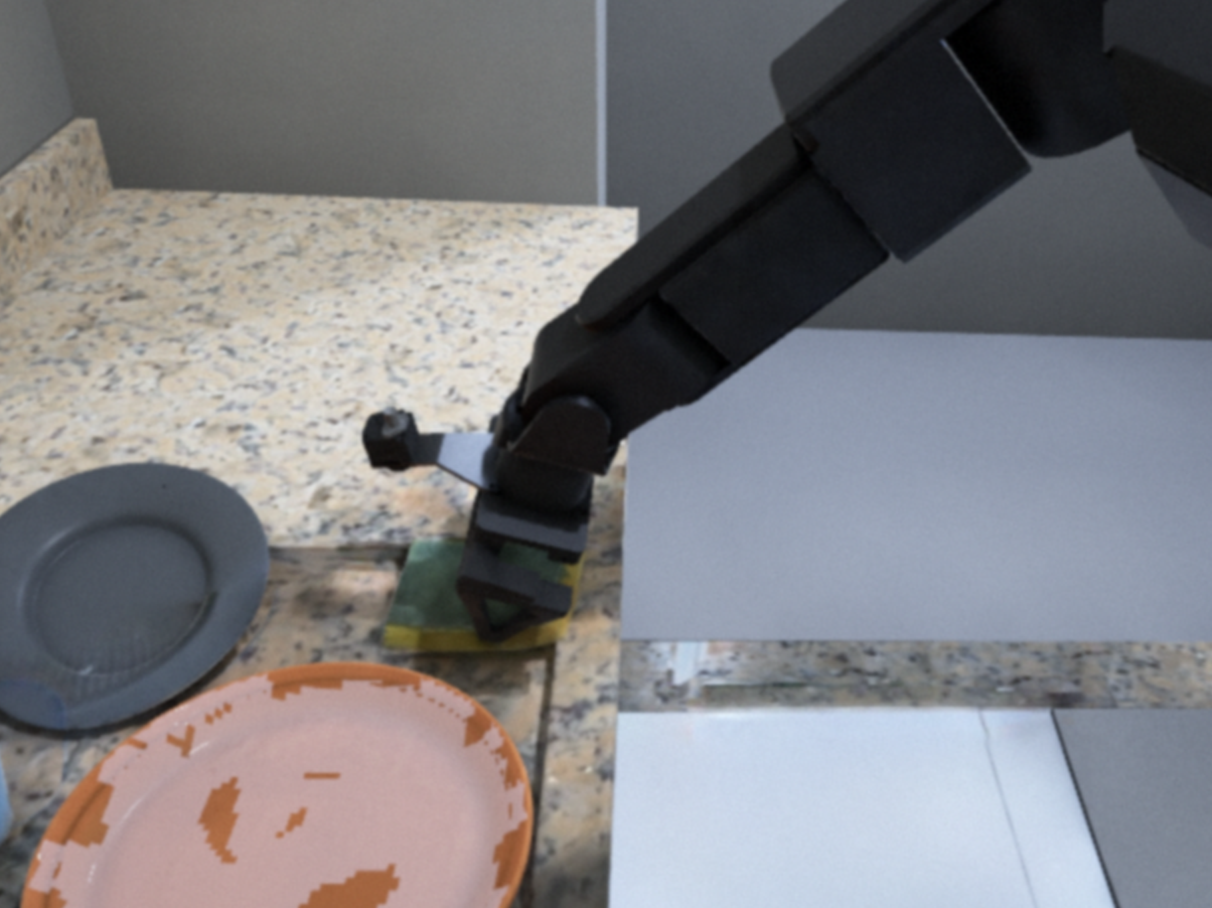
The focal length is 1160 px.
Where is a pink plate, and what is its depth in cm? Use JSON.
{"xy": [264, 876], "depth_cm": 60.0}
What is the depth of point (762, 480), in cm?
242.8
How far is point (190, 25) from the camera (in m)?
1.18
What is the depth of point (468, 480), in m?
0.68
